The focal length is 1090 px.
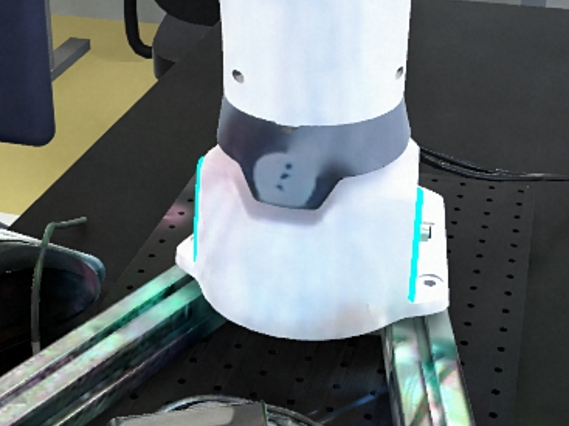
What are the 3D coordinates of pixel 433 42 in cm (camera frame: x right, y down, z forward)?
(18.3, -21.1, 137.1)

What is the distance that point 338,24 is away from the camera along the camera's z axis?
601 millimetres

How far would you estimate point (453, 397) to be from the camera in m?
0.66

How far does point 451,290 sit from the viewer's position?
0.84m

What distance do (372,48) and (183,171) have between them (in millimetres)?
448

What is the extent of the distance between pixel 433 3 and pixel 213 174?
0.89m

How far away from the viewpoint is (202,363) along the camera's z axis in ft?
2.46

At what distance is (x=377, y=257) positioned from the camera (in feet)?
2.22

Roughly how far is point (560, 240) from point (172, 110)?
0.44 meters

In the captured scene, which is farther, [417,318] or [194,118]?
[194,118]

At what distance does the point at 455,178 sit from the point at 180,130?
288mm

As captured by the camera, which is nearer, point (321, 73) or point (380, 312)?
point (321, 73)

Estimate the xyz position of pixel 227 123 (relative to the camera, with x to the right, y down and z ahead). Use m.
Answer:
(-0.035, -0.055, 0.663)

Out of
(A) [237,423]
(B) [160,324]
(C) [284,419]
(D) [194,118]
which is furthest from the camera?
(D) [194,118]

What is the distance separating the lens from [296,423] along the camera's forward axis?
2.194 ft

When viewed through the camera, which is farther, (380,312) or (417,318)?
(417,318)

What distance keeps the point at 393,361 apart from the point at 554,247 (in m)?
0.28

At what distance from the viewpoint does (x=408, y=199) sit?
67.4 cm

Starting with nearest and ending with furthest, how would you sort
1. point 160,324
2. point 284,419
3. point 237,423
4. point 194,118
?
point 237,423, point 284,419, point 160,324, point 194,118

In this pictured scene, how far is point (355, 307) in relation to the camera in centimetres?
68.1

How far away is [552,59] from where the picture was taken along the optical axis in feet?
4.35

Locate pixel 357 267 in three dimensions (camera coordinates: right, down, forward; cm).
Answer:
(4.4, 3.3, 67.3)

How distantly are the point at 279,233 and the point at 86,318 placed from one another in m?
0.22
